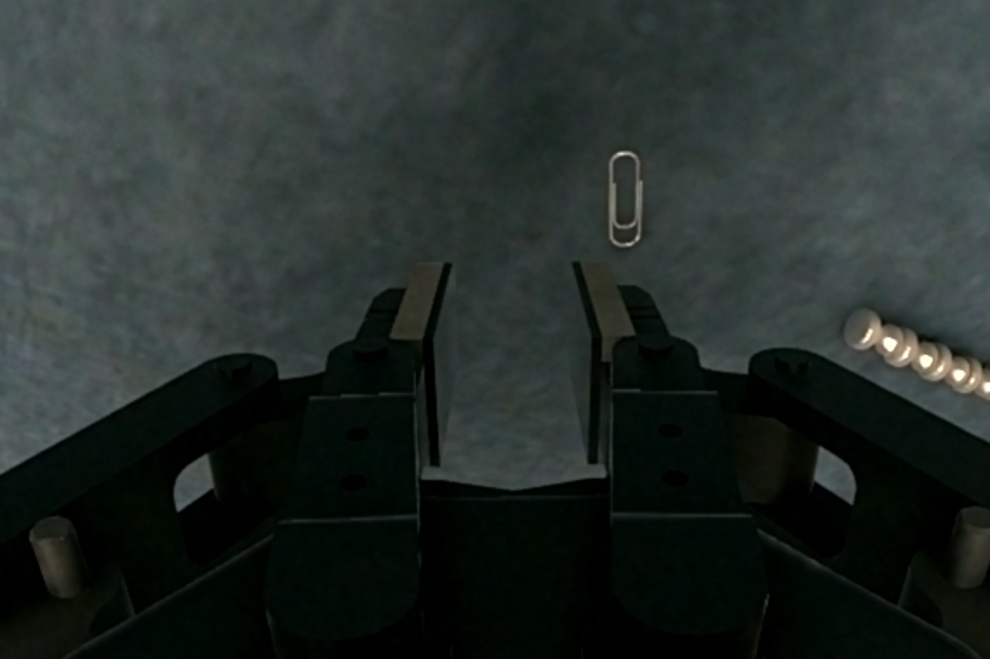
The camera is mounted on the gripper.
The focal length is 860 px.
Input: Please say distance from gripper finger tip until pixel (298, 120). [inches] Answer in a sentence.
Output: The fingertips are 2.7 inches from pixel (298, 120).
